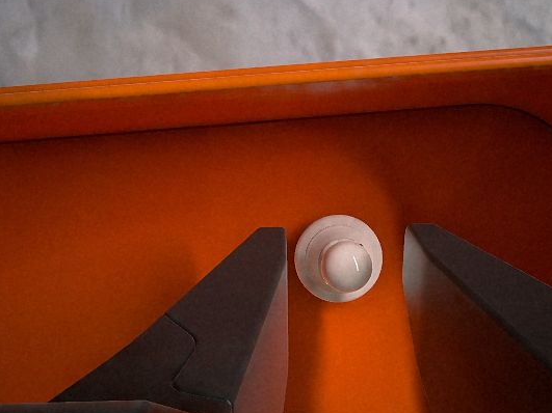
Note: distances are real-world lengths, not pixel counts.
Q1. What is the Euclidean distance between the spot at (379, 265) and the spot at (496, 25)?
A1. Approx. 2.1 inches.

Q2. Find the distance between the spot at (349, 352) and the camera.
A2. Approx. 5.3 inches.

Q3. Tell me how far into the scene the spot at (379, 265) sits, measured from the camera.
A3. Approx. 5.0 inches.

Q4. The spot at (318, 180) is how far from the camera?
A4. Approx. 5.3 inches.

Q5. What distance is the spot at (496, 25) from the camera at?
A5. Approx. 5.4 inches.

Q6. Please give distance of the spot at (318, 180) from the spot at (32, 282).
A6. Approx. 2.2 inches.

Q7. Report the depth value at the spot at (83, 262).
A7. Approx. 5.3 inches.

Q8. How far back from the lens is the spot at (432, 272)?
A8. Approx. 3.5 inches.

